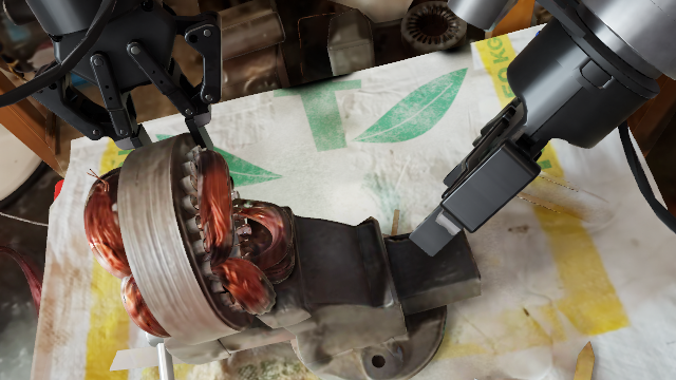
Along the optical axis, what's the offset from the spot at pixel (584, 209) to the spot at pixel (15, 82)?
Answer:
24.6 in
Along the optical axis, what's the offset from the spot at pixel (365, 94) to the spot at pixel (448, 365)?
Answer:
-7.6 in
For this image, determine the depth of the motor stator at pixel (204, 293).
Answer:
14.4 in
